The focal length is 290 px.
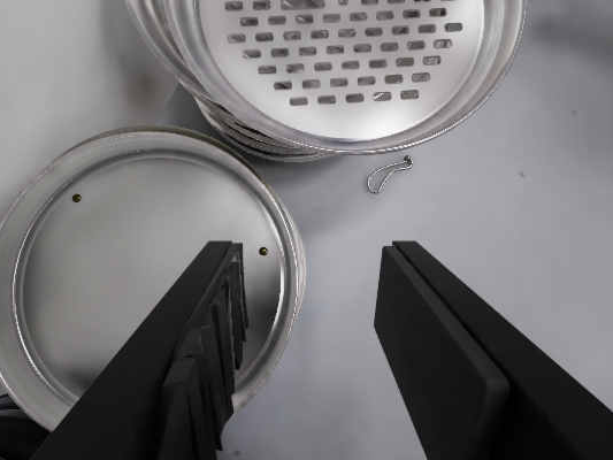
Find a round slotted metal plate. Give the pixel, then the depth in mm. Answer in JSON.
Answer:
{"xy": [368, 124], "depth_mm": 126}

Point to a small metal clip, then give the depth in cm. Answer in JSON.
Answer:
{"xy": [408, 158], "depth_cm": 22.2}

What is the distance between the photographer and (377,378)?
210 mm

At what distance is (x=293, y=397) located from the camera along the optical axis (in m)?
0.206

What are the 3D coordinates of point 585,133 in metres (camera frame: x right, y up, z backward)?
(0.216, 0.075, -0.235)

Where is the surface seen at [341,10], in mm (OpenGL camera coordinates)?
(15, 99, -131)

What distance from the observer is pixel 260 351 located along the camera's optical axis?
0.141m

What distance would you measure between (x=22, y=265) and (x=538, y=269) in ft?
1.070

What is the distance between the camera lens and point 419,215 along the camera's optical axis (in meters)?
0.223

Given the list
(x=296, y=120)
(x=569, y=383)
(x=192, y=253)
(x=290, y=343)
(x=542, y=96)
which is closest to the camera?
(x=569, y=383)

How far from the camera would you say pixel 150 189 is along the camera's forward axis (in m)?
0.145

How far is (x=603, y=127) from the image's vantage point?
0.236 metres

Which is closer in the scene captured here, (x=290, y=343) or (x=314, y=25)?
(x=314, y=25)

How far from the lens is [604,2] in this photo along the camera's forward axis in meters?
0.246

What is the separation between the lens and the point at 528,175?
22.9 centimetres

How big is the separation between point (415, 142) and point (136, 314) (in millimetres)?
149

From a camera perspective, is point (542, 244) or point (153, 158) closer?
point (153, 158)

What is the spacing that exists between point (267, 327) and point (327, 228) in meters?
0.098
